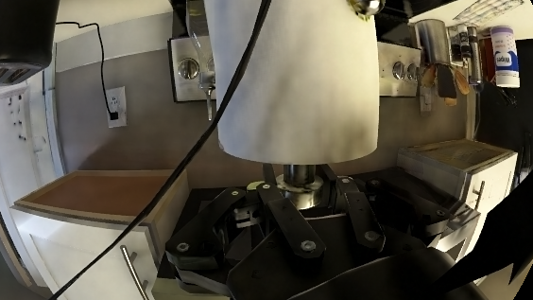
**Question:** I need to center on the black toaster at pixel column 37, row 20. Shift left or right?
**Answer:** Left, judging by the image.

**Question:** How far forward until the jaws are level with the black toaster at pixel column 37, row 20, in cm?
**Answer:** About 5.0 cm, forward only.

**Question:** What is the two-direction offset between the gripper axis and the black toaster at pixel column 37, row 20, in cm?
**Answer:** You'd move 35.0 cm to the left and 19.2 cm up.

